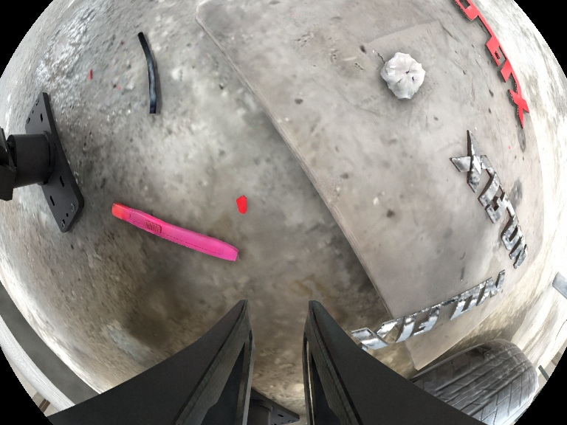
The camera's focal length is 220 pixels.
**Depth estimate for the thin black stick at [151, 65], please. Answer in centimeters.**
13.9 centimeters

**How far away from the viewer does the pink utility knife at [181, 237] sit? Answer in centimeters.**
17.6 centimeters

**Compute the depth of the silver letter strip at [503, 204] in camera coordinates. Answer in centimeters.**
13.3 centimeters

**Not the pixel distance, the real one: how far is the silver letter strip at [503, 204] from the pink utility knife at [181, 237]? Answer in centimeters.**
31.0 centimeters

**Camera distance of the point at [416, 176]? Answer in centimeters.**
13.4 centimeters

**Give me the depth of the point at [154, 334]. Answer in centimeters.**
21.1 centimeters

